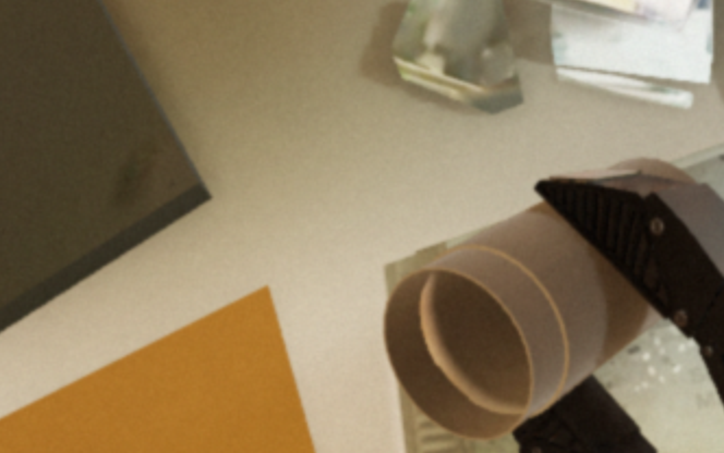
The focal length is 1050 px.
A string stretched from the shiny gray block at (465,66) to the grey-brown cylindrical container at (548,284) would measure 19.8 cm.
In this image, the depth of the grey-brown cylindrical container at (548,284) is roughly 30.1 cm.
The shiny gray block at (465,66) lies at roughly 47.8 cm from the camera.
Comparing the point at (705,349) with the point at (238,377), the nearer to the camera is the point at (705,349).
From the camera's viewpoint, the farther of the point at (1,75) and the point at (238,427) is the point at (1,75).
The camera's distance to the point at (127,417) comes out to 47.5 cm.
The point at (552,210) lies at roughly 33.6 cm from the camera.
